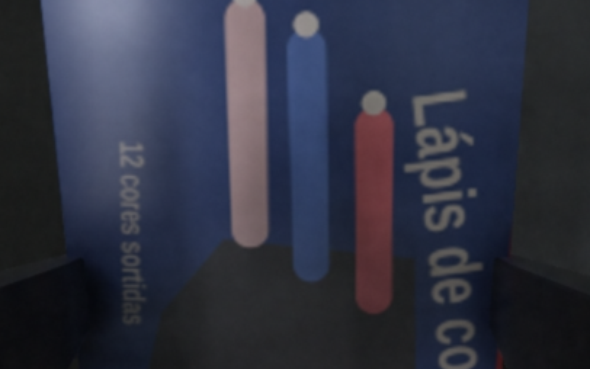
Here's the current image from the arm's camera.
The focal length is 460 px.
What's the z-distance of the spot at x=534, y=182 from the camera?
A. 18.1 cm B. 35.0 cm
A
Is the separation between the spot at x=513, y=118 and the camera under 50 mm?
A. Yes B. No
B
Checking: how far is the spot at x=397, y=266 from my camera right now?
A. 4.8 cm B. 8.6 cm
B
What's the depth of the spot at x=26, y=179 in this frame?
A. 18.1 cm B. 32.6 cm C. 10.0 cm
A
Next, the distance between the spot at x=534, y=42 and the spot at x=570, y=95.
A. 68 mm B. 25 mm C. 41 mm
B
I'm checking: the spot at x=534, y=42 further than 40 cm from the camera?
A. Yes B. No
B
